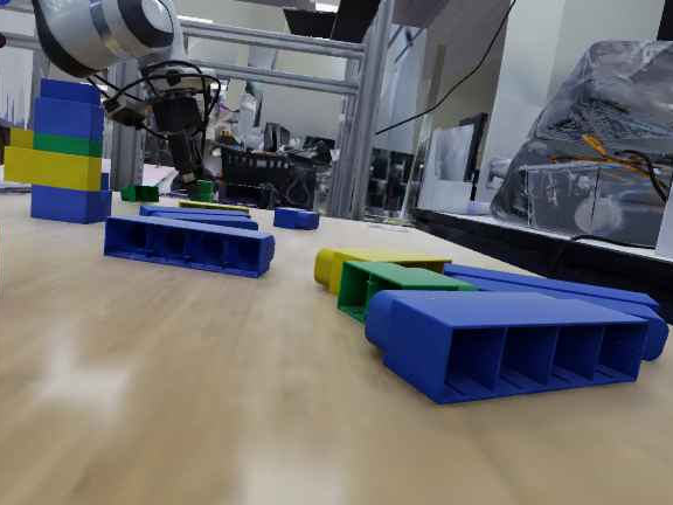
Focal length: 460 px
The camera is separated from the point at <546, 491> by 5.1 inches.
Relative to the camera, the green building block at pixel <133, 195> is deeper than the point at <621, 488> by 27.9 inches.
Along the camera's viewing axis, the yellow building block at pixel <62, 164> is 19.2 inches out.
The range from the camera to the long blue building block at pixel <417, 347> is 7.3 inches.
